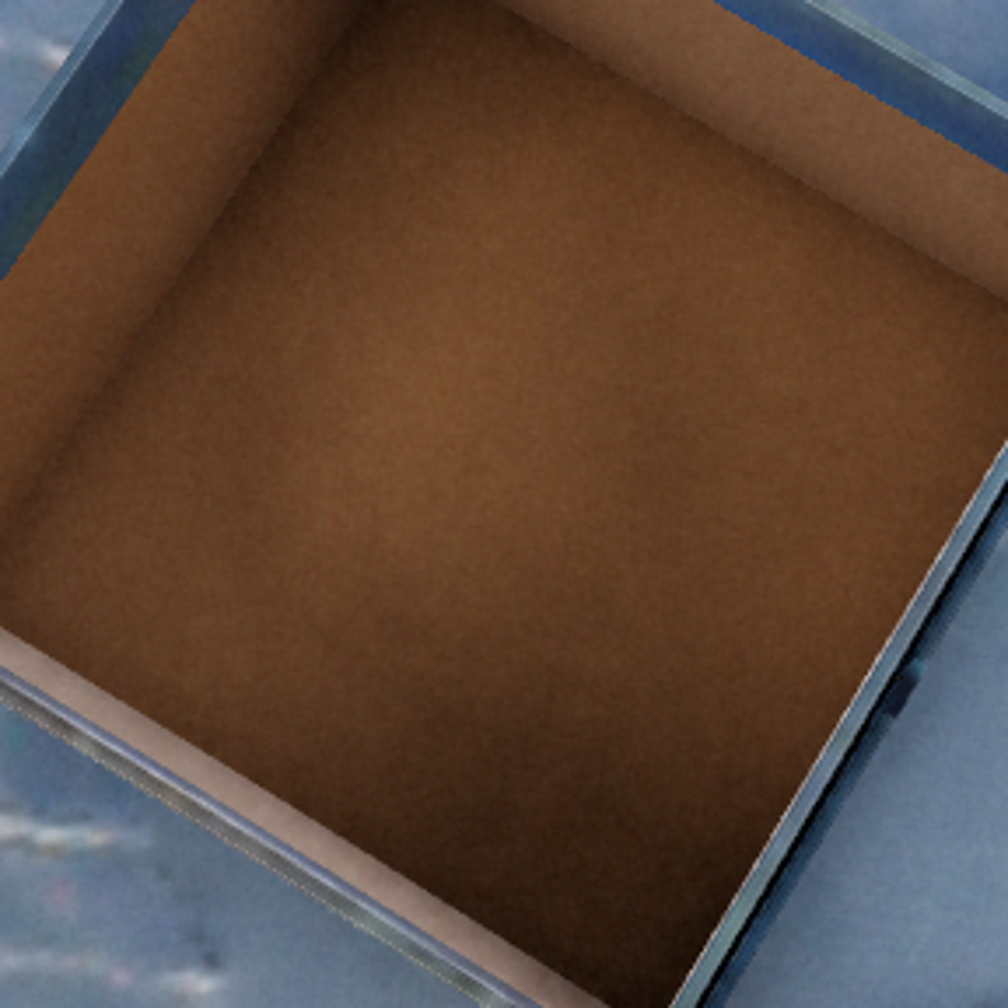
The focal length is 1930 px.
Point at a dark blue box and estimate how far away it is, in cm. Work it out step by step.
Position in the image: (372, 467)
Endpoints: (22, 122), (902, 650)
Size in the image = √((902 − 22)² + (650 − 122)²) = 1026 px
Physical size ≈ 16.0 cm
Distance = focal length × physical size / size in the image = 1930 × 16.0 / 1026 = 30.1 cm
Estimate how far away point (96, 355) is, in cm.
32.5
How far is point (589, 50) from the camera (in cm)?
34.2
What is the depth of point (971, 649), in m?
0.342
